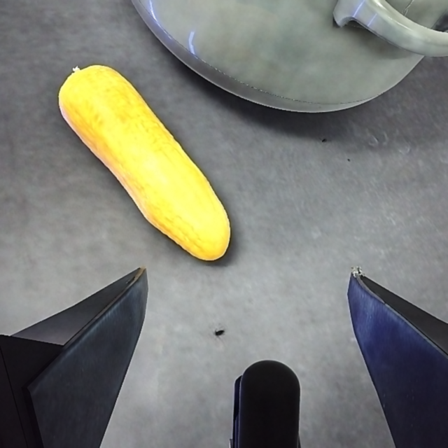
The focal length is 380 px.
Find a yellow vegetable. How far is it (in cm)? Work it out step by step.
Position in the image: (178, 202)
Edge pixels: (73, 72), (223, 254)
Size in the image = √((223 − 73)² + (254 − 72)²) = 236 px
Actual size ≈ 12.5 cm
Distance from the camera = focal length × actual size / size in the image = 380 × 12.5 / 236 = 20.1 cm
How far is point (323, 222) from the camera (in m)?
0.264
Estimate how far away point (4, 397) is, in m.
0.064
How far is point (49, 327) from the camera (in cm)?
8.9
